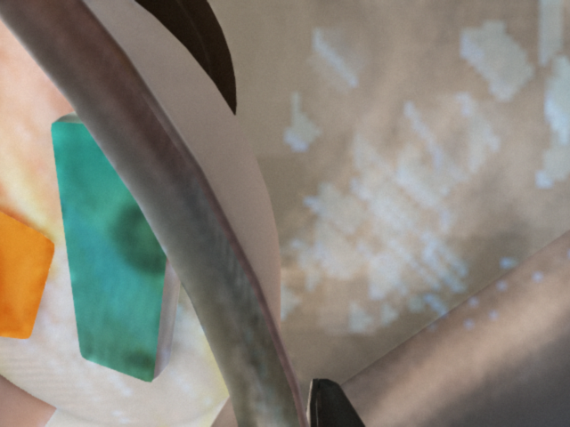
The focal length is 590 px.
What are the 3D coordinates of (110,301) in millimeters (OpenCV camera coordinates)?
(-42, 21, 141)

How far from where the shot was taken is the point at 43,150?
0.469 feet

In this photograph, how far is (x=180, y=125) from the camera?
0.261ft

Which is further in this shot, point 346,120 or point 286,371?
point 346,120

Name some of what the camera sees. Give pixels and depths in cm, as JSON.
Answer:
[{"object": "orange scraper", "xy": [11, 287], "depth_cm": 16.2}]

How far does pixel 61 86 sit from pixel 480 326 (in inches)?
6.55

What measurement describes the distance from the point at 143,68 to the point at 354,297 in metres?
0.141

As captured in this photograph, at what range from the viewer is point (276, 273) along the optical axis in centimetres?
11.3

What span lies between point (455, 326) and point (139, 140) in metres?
0.162

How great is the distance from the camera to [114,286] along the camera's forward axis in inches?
5.46

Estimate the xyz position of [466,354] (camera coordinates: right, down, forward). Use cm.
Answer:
(5.9, 4.6, 19.5)

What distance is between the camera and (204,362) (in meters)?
0.153

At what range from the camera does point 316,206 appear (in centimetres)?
19.5

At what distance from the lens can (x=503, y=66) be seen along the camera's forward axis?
0.523 ft

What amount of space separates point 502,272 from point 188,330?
0.321 feet

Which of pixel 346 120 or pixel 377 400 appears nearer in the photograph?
pixel 346 120

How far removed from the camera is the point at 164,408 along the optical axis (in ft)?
0.547
